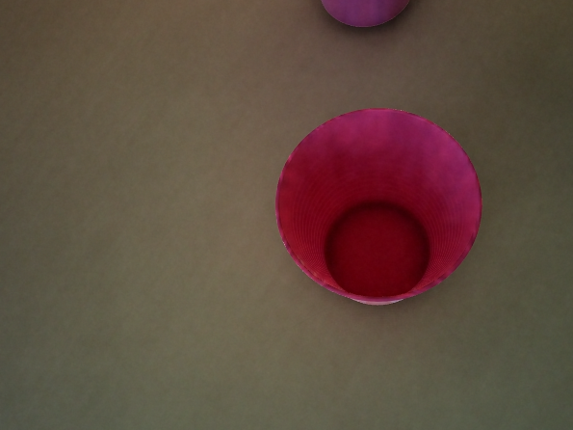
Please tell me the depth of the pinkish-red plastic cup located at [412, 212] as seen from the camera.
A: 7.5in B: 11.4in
B

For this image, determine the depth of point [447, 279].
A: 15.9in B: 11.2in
B

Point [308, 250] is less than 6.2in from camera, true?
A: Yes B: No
B

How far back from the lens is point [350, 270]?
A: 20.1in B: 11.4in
B

